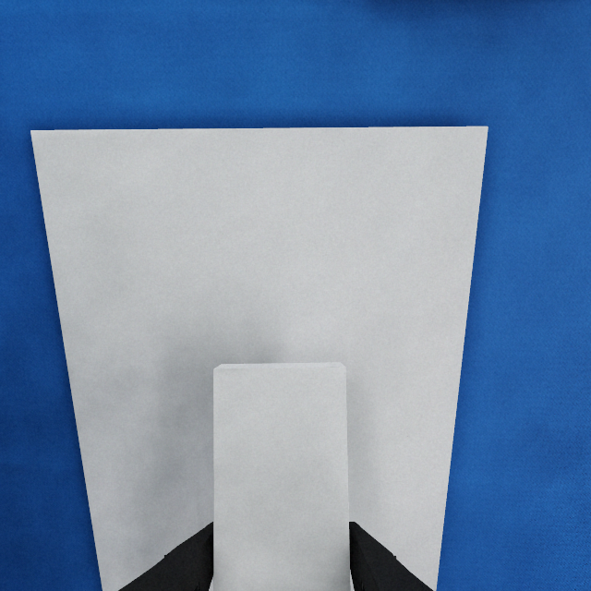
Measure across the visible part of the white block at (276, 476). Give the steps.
Physical size ≈ 5.4 cm
Opposite edges: (213, 476), (348, 476)
Apparent size = 348 - 213 = 135 px
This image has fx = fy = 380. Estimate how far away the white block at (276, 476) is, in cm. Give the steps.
Distance from the camera = focal length × physical size / apparent size = 380 × 5.4 / 135 = 15.2 cm
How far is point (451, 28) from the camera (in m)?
0.182
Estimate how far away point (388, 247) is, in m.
0.191
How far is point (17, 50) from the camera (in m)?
0.194
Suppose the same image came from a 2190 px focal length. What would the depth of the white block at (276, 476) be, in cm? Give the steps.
Distance from the camera = focal length × physical size / apparent size = 2190 × 5.4 / 135 = 87.6 cm
